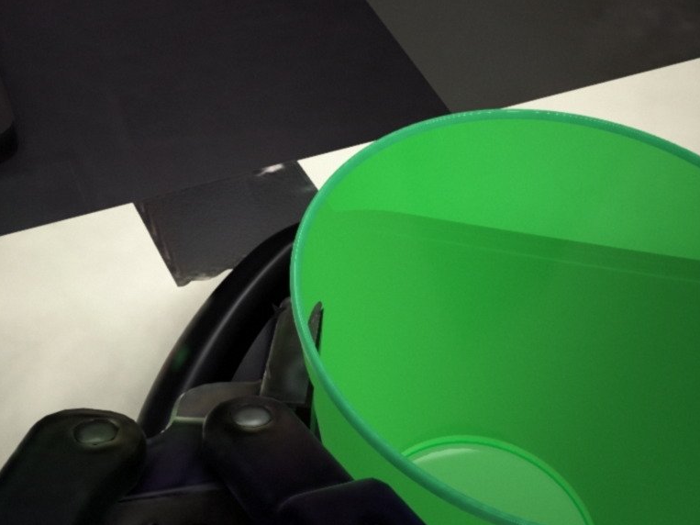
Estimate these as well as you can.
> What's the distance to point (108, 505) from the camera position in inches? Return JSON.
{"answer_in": 4.3}
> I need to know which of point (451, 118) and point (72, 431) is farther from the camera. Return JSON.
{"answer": "point (451, 118)"}
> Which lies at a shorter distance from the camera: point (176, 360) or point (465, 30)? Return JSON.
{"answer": "point (176, 360)"}
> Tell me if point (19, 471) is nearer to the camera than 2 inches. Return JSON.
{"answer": false}
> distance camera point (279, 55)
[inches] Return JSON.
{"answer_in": 15.6}
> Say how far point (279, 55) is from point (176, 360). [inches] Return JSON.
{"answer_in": 8.8}
